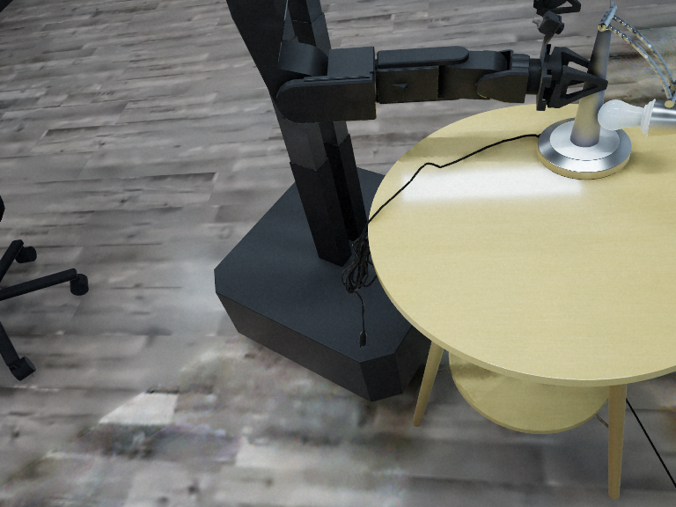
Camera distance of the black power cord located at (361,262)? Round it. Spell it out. One hundred four centimetres
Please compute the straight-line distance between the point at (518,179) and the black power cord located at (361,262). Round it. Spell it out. Thirty-two centimetres
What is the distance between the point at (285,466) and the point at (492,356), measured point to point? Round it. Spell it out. Eighty-eight centimetres
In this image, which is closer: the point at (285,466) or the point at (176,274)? The point at (285,466)
